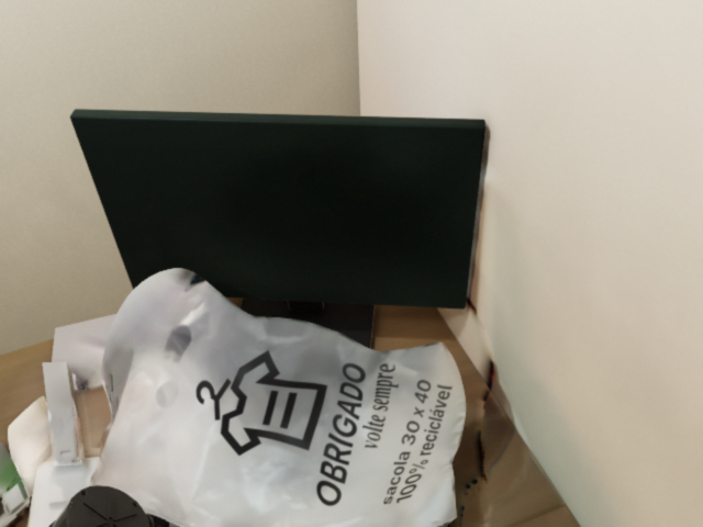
less depth (the spot at (x=277, y=239) vs the spot at (x=56, y=230)) ... The spot at (x=277, y=239).
range to the cream folded paper at (x=33, y=432) ... 890 mm.
camera-to-white box at (x=55, y=385) distance ... 932 mm.
